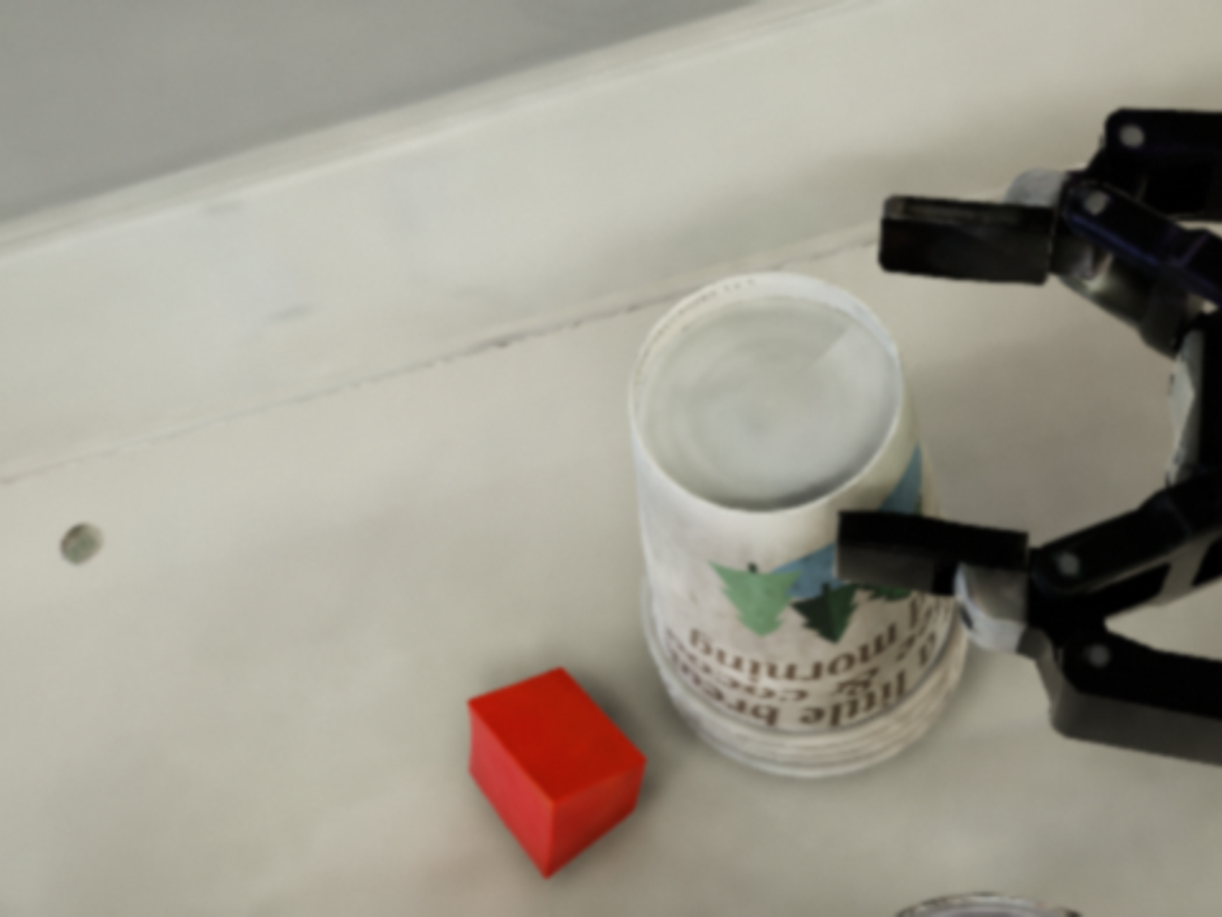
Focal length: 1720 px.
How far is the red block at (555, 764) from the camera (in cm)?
49.0
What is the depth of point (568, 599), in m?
0.52
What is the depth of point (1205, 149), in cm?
36.7
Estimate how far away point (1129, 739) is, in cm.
33.3
